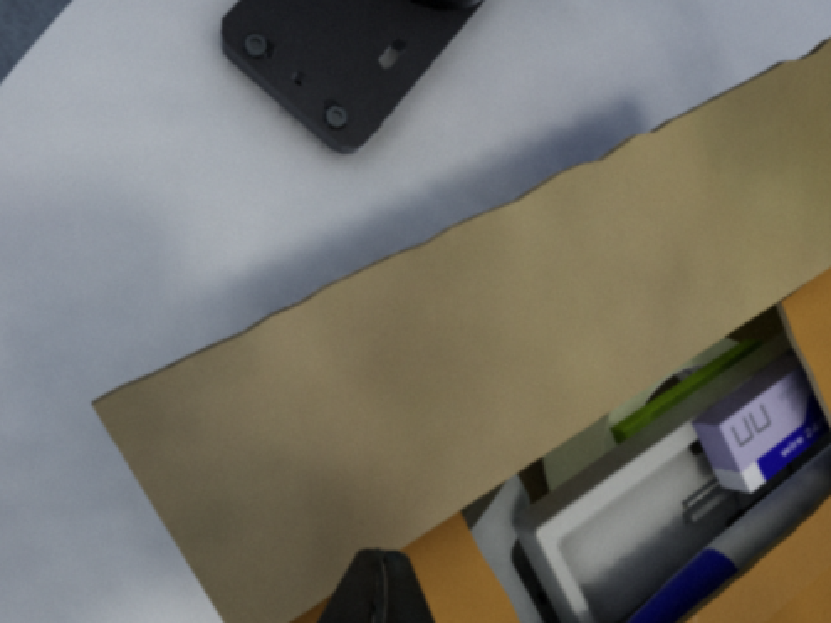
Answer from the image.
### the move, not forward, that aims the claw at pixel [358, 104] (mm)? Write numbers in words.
left: fourteen millimetres and up: forty-three millimetres

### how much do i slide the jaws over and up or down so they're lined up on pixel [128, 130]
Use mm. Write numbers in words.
left: ninety-nine millimetres and up: thirty-six millimetres

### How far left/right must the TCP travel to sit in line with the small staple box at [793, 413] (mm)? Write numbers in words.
right: one hundred forty-one millimetres

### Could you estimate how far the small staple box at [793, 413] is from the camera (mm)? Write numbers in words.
two hundred forty millimetres

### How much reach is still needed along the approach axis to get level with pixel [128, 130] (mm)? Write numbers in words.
one hundred ninety-three millimetres

